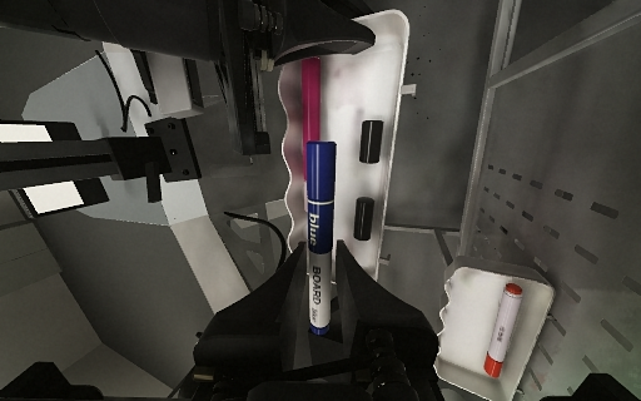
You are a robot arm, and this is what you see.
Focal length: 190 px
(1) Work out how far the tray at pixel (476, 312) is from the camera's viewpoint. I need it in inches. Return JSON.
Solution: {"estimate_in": 9.7}
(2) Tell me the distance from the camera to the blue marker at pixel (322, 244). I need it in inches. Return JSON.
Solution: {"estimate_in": 4.4}
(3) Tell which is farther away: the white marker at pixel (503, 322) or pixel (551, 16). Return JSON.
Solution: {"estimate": "pixel (551, 16)"}
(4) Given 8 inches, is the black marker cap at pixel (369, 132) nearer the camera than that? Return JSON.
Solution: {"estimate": true}
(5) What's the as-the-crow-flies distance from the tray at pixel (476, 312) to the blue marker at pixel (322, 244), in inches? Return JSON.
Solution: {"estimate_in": 10.8}
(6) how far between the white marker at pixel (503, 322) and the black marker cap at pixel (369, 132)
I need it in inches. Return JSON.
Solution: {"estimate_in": 11.0}
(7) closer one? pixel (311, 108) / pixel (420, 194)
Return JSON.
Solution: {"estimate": "pixel (311, 108)"}
